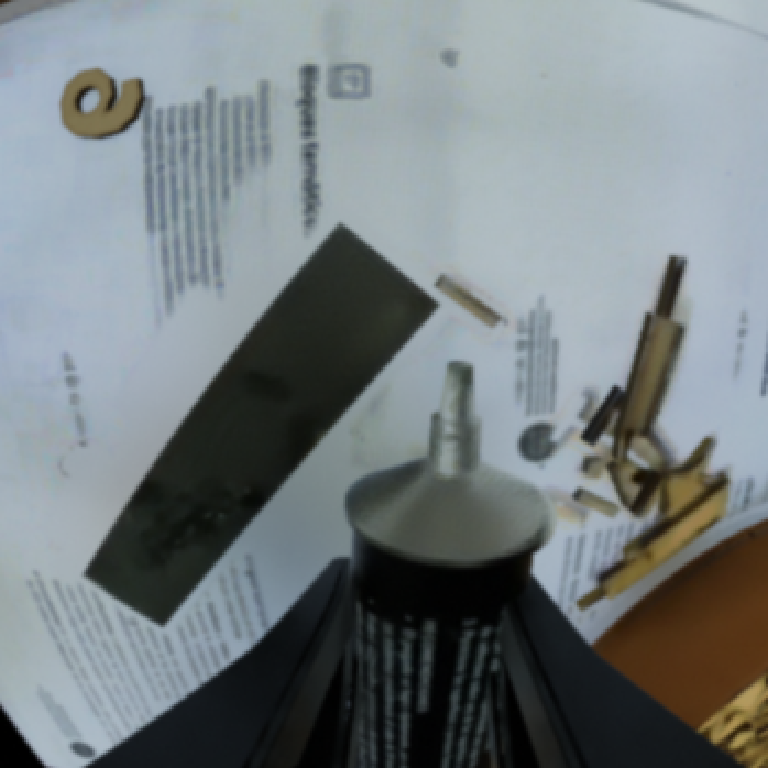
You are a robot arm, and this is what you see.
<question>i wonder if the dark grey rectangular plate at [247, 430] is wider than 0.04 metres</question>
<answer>No</answer>
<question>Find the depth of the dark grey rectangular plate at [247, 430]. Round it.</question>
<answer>0.10 metres</answer>
